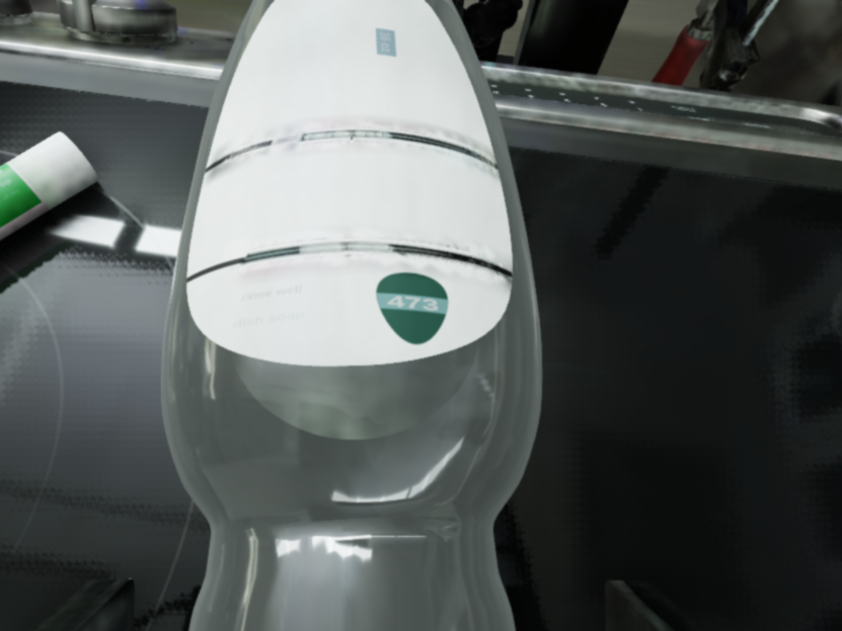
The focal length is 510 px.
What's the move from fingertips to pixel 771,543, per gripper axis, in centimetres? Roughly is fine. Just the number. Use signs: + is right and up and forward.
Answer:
[10, 0, 2]
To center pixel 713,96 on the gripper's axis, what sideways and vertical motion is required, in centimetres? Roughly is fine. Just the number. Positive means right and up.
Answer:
[18, 18]
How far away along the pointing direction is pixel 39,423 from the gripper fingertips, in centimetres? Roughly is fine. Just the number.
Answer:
3
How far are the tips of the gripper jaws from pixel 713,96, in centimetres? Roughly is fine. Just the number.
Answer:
30
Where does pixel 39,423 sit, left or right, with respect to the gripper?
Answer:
left
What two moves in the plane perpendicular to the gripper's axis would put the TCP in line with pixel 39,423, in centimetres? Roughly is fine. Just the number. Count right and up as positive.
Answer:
[-9, 3]
